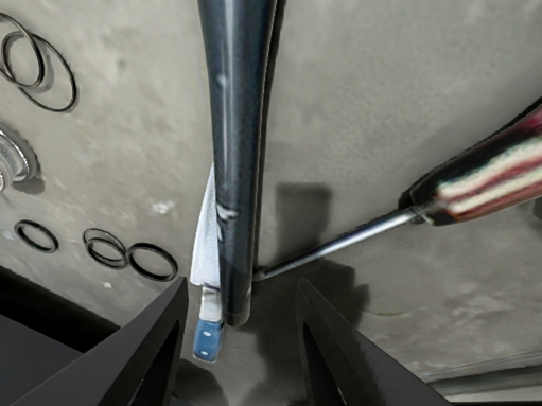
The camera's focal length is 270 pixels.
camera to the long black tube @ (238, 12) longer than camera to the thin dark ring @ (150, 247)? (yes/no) No
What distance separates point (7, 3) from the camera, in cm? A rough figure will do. Roughly 11 cm
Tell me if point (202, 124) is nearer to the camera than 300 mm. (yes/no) Yes
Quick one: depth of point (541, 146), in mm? Roughly 94 mm
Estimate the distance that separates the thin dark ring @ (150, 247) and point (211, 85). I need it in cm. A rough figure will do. Roughly 14 cm
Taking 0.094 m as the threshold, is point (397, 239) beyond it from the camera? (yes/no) Yes
